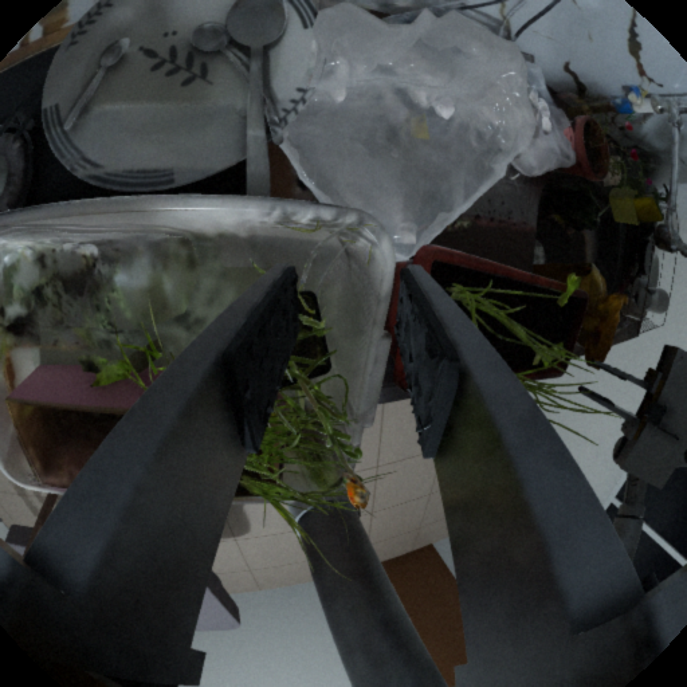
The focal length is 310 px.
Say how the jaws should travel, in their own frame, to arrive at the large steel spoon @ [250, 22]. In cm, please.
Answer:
9.1 cm to the left, then 20.8 cm up, then 18.1 cm forward
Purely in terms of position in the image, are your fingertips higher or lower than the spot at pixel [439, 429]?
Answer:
higher
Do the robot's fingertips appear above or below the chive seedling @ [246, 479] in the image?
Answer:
above
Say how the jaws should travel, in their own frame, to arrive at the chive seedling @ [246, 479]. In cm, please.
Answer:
9.0 cm to the left, then 19.0 cm down, then 6.4 cm forward
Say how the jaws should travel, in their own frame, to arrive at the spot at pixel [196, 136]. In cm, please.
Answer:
12.6 cm to the left, then 8.9 cm up, then 15.4 cm forward
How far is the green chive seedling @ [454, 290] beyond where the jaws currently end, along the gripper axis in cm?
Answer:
18.1 cm
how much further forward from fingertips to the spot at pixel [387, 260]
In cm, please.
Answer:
13.0 cm
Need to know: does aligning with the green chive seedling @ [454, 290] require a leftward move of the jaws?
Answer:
no
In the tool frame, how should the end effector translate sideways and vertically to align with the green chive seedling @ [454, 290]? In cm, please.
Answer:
9.7 cm to the right, then 5.6 cm down
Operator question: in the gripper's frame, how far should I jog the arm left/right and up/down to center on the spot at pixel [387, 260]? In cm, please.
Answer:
2.5 cm to the right, then 1.8 cm down
